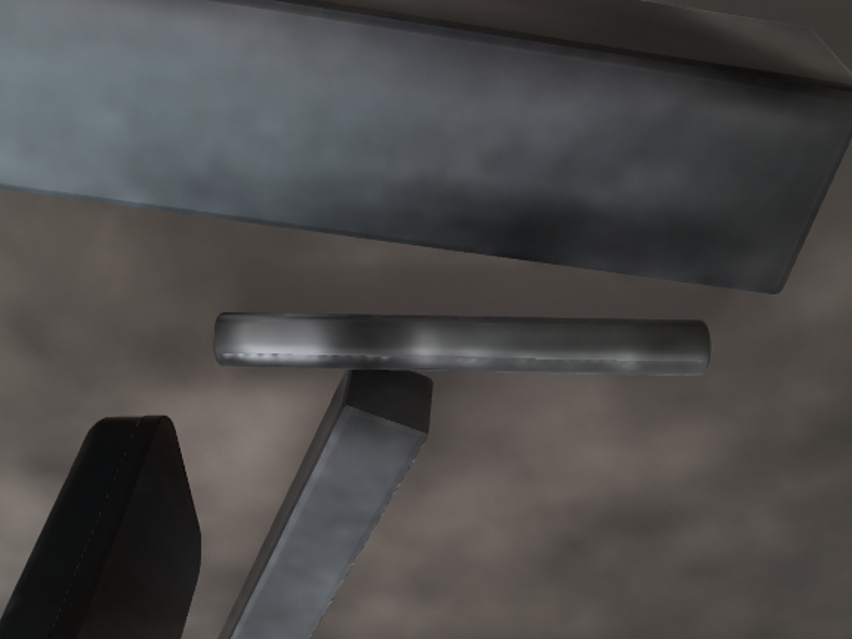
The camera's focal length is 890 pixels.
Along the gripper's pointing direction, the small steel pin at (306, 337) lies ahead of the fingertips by 10 millimeters.
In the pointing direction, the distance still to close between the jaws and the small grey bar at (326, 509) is 6 millimeters.
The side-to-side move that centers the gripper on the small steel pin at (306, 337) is 24 millimeters to the left.
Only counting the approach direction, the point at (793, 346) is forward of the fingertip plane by 16 millimeters.
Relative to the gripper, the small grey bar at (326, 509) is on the left.
